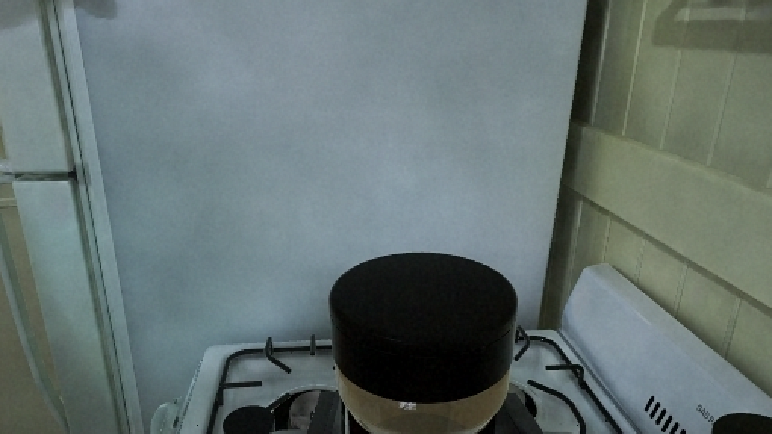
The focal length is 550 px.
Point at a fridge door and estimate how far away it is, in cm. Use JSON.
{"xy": [64, 235], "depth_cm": 72.2}
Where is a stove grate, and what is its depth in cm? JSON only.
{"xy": [218, 403], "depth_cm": 64.7}
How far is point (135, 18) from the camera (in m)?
0.64
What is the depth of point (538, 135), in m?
0.77
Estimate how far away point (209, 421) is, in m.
0.62
